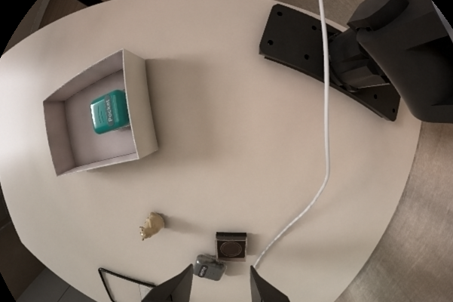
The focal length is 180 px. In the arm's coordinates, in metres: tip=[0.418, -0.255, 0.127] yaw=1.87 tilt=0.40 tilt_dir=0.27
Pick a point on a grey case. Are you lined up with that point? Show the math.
Grey case: at (212, 268)
Where the gripper would land: (223, 248)
Offset right in the image: about -0.016 m
Offset up in the image: about -0.039 m
Image right, in the arm's axes = (cos(yaw), sin(yaw)) = (cos(1.87), sin(1.87)) = (-0.295, 0.956)
Image up, in the arm's axes = (-sin(yaw), cos(yaw)) = (-0.956, -0.295)
Move = offset right * image right + offset up * image up = -0.016 * (-0.295, 0.956) + (-0.039) * (-0.956, -0.295) = (0.042, -0.004) m
Goal = tip + move = (0.418, -0.255) + (0.042, -0.004) = (0.460, -0.259) m
Length of the move = sqrt(0.042^2 + (-0.004)^2) = 0.042 m
Lined up (within 0.02 m)? 0.042 >= 0.02, so no
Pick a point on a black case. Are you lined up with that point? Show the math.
Black case: at (233, 252)
Where the gripper would land: (223, 248)
Offset right in the image: about 0.013 m
Offset up in the image: about -0.007 m
Image right, in the arm's axes = (cos(yaw), sin(yaw)) = (cos(1.87), sin(1.87)) = (-0.295, 0.956)
Image up, in the arm's axes = (-sin(yaw), cos(yaw)) = (-0.956, -0.295)
Move = offset right * image right + offset up * image up = 0.013 * (-0.295, 0.956) + (-0.007) * (-0.956, -0.295) = (0.003, 0.014) m
Goal = tip + move = (0.418, -0.255) + (0.003, 0.014) = (0.421, -0.241) m
Length of the move = sqrt(0.003^2 + 0.014^2) = 0.014 m
Lined up (within 0.02 m)? 0.014 < 0.02, so yes
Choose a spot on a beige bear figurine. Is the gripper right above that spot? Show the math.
Beige bear figurine: at (151, 226)
Where the gripper would land: (223, 248)
Offset right in the image: about -0.089 m
Offset up in the image: about 0.037 m
Image right, in the arm's axes = (cos(yaw), sin(yaw)) = (cos(1.87), sin(1.87)) = (-0.295, 0.956)
Image up, in the arm's axes = (-sin(yaw), cos(yaw)) = (-0.956, -0.295)
Move = offset right * image right + offset up * image up = -0.089 * (-0.295, 0.956) + 0.037 * (-0.956, -0.295) = (-0.009, -0.096) m
Goal = tip + move = (0.418, -0.255) + (-0.009, -0.096) = (0.409, -0.351) m
Length of the move = sqrt((-0.009)^2 + (-0.096)^2) = 0.096 m
Lined up (within 0.02 m)? 0.096 >= 0.02, so no
